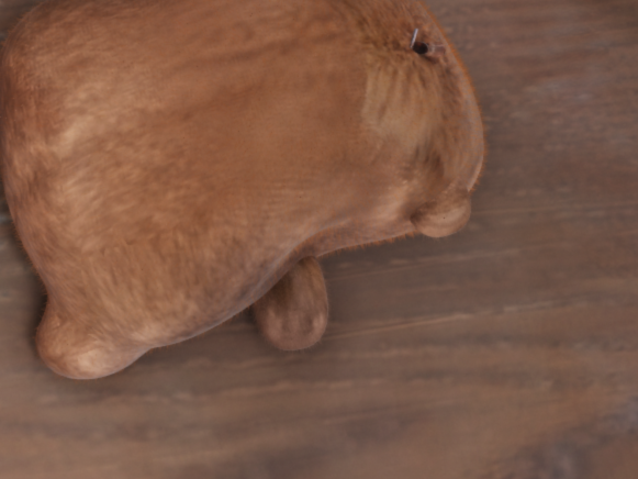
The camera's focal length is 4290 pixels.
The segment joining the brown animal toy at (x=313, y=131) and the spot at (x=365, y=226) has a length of 1.5 inches.
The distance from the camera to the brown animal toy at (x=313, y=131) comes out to 35.8 inches.
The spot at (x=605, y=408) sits 38.4 inches from the camera.
